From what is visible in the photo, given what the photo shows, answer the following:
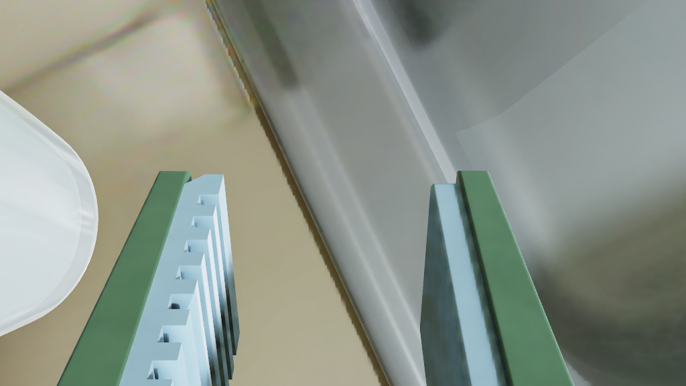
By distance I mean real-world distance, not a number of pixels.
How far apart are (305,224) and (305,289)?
0.057 feet

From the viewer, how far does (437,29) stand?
0.324 meters

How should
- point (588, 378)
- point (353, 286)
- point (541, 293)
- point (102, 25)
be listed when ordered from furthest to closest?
point (541, 293) > point (588, 378) > point (102, 25) > point (353, 286)

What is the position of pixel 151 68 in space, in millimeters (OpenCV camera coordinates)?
(-54, -35, 212)

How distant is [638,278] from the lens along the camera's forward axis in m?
0.303

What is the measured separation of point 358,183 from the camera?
0.658 feet

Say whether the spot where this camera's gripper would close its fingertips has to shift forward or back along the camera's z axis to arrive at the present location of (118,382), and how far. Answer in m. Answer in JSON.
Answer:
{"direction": "back", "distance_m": 0.032}

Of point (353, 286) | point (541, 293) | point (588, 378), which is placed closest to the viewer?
point (353, 286)

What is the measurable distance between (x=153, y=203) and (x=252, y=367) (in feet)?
0.424

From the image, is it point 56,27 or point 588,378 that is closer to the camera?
point 56,27

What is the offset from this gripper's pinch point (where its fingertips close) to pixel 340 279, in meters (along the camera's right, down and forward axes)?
(0.002, 0.015, 0.109)

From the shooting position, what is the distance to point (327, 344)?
0.649 feet

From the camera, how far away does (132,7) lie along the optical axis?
0.215m

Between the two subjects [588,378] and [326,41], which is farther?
[588,378]

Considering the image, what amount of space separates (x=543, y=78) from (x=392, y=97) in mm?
137

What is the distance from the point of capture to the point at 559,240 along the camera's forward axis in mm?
309

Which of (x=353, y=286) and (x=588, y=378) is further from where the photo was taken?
(x=588, y=378)

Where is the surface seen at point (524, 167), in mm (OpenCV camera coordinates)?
(76, -11, 314)

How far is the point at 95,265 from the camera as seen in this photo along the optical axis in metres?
0.208

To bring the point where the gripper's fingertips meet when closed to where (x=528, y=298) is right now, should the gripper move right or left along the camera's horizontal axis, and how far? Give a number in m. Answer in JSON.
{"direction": "right", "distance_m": 0.019}

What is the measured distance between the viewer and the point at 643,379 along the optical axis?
0.908ft

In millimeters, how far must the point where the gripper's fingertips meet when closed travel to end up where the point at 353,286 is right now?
105

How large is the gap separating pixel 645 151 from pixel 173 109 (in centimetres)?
19.8

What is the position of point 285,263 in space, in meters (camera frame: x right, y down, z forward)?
(-0.015, 0.019, 0.202)

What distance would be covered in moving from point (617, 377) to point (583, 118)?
106 millimetres

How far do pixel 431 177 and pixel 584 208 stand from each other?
0.134 metres

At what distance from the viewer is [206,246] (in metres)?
0.074
